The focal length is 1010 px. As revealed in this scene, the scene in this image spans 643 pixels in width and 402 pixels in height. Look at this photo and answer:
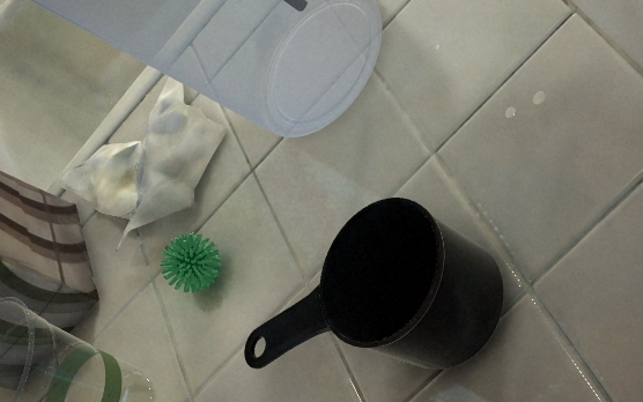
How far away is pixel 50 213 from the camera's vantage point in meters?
0.796

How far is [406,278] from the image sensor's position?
55.4 centimetres

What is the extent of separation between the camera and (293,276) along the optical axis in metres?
0.624

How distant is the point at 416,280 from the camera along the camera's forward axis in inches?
21.71

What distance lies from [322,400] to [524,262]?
144mm

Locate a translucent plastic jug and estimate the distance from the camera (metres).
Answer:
(295, 19), 0.587 metres

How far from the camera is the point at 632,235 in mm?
473

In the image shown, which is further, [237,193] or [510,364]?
[237,193]

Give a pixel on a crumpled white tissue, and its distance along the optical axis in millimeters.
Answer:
[182, 161], 735 millimeters

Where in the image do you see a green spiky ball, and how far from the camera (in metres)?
[198, 272], 0.656 metres

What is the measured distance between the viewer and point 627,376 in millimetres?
449

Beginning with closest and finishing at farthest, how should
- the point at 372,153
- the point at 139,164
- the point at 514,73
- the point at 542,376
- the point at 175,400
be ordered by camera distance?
the point at 542,376 → the point at 514,73 → the point at 372,153 → the point at 175,400 → the point at 139,164

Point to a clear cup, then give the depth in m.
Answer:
(20, 350), 0.667 m

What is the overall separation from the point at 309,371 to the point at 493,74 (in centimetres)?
20.1

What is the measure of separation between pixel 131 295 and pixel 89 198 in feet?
0.299

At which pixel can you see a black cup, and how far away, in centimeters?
(423,295), 54.4 centimeters

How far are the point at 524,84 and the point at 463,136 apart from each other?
0.045 meters

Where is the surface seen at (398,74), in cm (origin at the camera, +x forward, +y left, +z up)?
(62.6, -4.8, 7.9)

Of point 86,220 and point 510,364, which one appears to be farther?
point 86,220

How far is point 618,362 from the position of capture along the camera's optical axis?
17.89 inches

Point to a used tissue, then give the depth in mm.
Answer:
(104,180), 768 mm

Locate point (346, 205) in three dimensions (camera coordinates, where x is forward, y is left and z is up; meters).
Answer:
(0.615, -0.015, -0.002)

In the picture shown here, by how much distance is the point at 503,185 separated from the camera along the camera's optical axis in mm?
537
